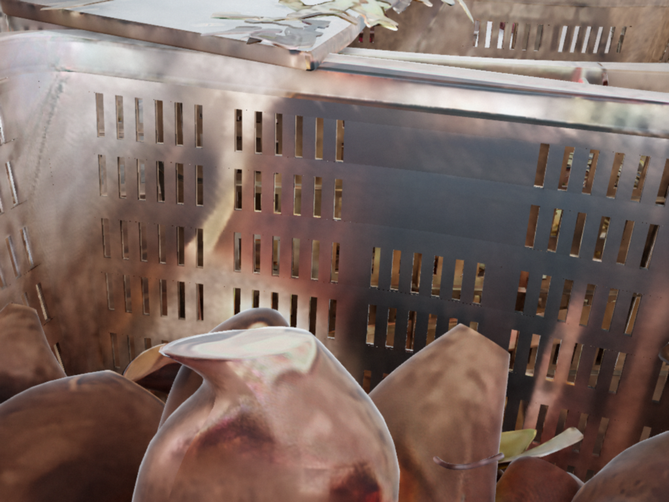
**Question:** Which one's further back, the scrap at (x=513, y=443) or the peels at (x=303, y=12)? Reply in plain English.
**Answer:** The peels is further.

**Question:** Depth to the crate at (x=404, y=153), please. A rough figure will do. Reply in plain English.
**Answer:** Roughly 40 centimeters from the viewpoint.

**Question:** camera to pixel (x=263, y=428) distance pls
A rough figure will do. Reply in plain English.
**Answer:** 22 centimeters from the camera.

**Question:** So how far away from us is pixel (x=363, y=182) in this picture? A rough figure will do. Reply in plain English.
**Answer:** Close to 41 centimeters.

**Question:** Tell me if pixel (x=42, y=152) is beyond 70 centimeters from the camera. Answer yes or no.
**Answer:** No

